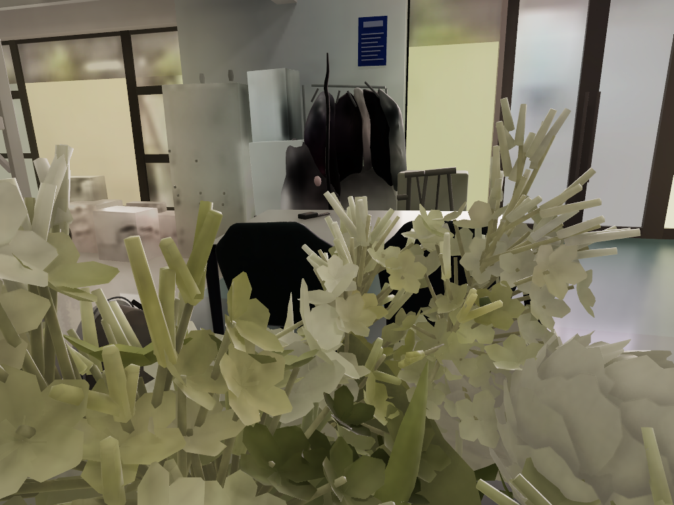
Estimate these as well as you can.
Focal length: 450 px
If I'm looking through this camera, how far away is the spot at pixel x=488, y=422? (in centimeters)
Maybe 8.3 centimeters.

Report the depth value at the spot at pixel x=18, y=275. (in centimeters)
About 3.6 centimeters.

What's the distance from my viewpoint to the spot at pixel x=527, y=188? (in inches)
It's roughly 3.4 inches from the lens.

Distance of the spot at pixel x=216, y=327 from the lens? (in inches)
Looks like 66.5 inches.

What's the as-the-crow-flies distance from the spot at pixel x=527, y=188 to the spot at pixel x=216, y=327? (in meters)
1.703 meters or so.

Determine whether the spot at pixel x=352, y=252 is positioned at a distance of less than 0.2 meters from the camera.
yes

